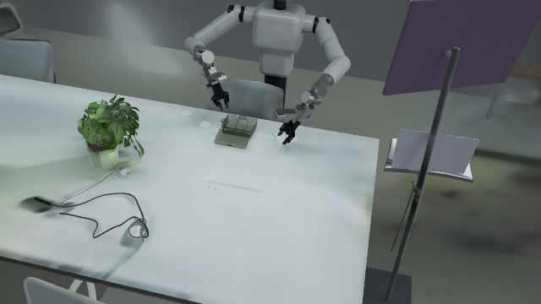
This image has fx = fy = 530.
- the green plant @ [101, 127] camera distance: 225 cm.
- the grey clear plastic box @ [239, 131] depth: 265 cm.
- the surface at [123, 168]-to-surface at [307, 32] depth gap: 41 cm.
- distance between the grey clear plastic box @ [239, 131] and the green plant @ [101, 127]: 69 cm.
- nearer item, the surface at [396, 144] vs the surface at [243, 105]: The surface at [396, 144].
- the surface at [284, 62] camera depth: 290 cm.
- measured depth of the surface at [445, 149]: 223 cm.
